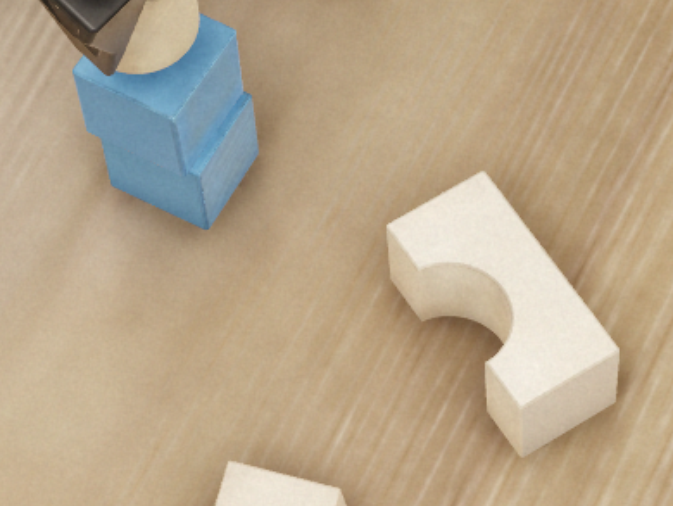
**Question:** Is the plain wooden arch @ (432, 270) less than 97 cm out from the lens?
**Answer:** yes

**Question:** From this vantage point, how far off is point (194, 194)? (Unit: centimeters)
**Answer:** approx. 77.2 cm

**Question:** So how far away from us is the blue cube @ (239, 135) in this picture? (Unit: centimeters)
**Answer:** approx. 77.7 cm

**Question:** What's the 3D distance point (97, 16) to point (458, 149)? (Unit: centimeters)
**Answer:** approx. 16.9 cm

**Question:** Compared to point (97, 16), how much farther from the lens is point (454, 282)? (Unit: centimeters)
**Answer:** approx. 10.4 cm

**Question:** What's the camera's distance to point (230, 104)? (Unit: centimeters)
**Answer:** approx. 76.8 cm

